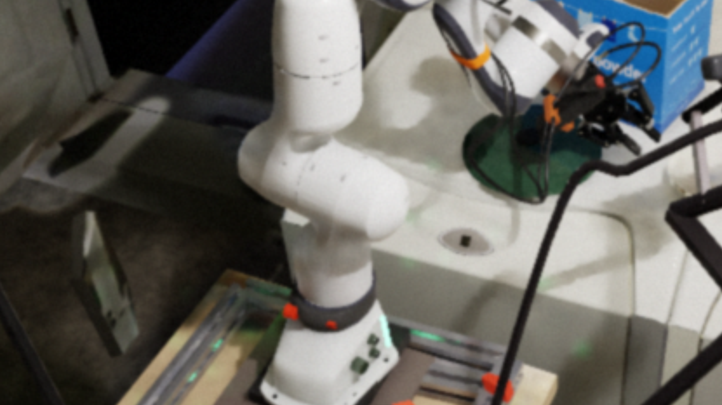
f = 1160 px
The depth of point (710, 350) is 1.3m.
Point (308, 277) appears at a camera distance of 1.6m.
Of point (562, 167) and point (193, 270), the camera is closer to point (562, 167).
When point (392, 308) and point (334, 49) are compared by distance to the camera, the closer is point (334, 49).
